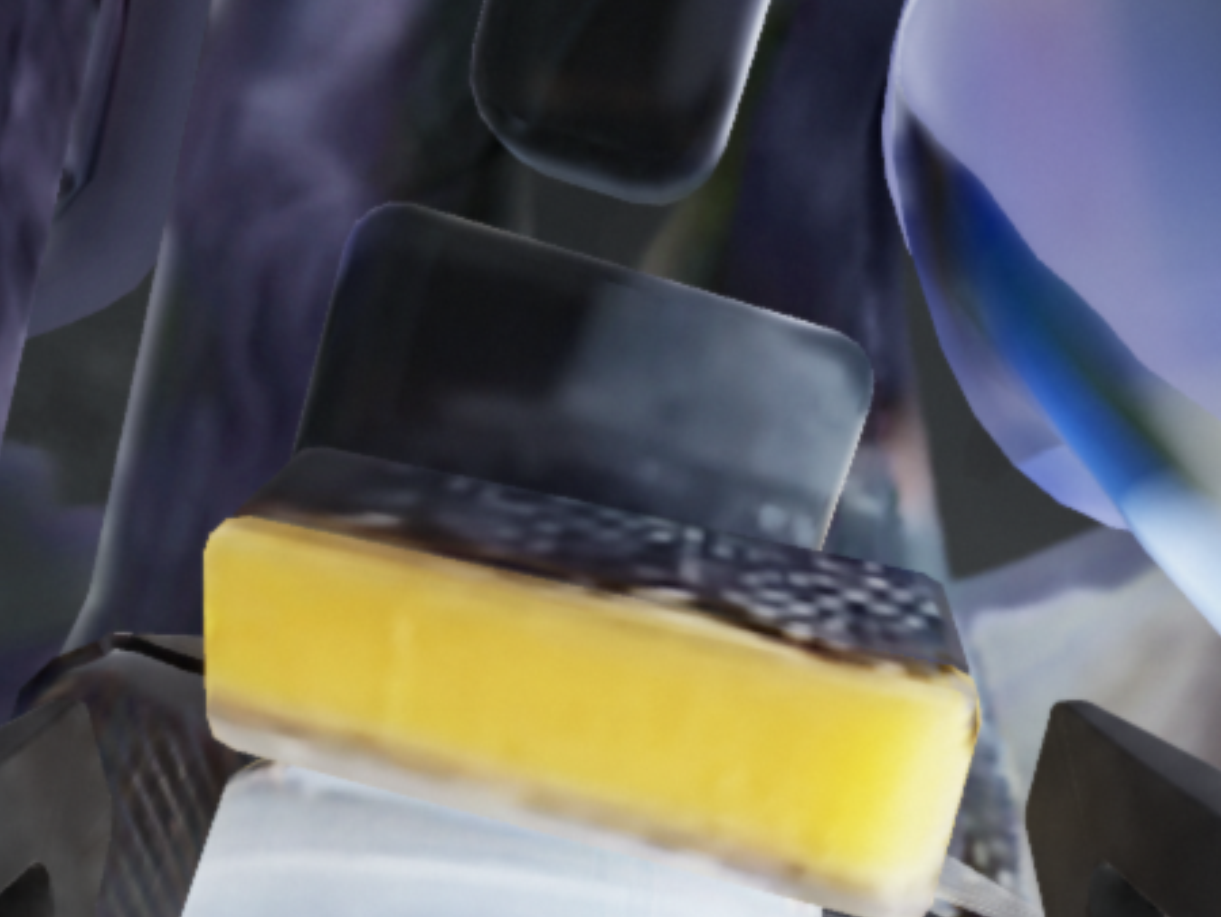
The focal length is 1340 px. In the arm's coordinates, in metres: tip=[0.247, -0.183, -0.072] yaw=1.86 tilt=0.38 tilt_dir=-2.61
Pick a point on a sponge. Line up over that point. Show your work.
Sponge: at (462, 630)
Going straight down, the gripper lands at: (573, 742)
Gap right in the image ≈ -0.010 m
Gap up in the image ≈ 0.010 m
Image right, in the arm's axes = (cos(yaw), sin(yaw)) = (cos(1.86), sin(1.86)) = (-0.285, 0.958)
Image up, in the arm's axes = (-sin(yaw), cos(yaw)) = (-0.958, -0.285)
Move = gap right · image right + gap up · image up = -0.010 · (-0.285, 0.958) + 0.010 · (-0.958, -0.285) = (-0.007, -0.012) m
New position = tip + move = (0.247, -0.183) + (-0.007, -0.012) = (0.240, -0.195) m
Distance to move = √((-0.007)² + (-0.012)²) = 0.014 m
Lined up already (within 0.02 m)? 0.014 < 0.02, so yes
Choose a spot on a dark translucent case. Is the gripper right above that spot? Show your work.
Dark translucent case: at (723, 383)
Going straight down, the gripper lands at: (573, 742)
Gap right in the image ≈ 0.014 m
Gap up in the image ≈ 0.031 m
Image right, in the arm's axes = (cos(yaw), sin(yaw)) = (cos(1.86), sin(1.86)) = (-0.285, 0.958)
Image up, in the arm's axes = (-sin(yaw), cos(yaw)) = (-0.958, -0.285)
Move = gap right · image right + gap up · image up = 0.014 · (-0.285, 0.958) + 0.031 · (-0.958, -0.285) = (-0.034, 0.005) m
New position = tip + move = (0.247, -0.183) + (-0.034, 0.005) = (0.213, -0.178) m
Distance to move = √((-0.034)² + 0.005²) = 0.034 m
Lined up (within 0.02 m)? 0.034 ≥ 0.02, so no
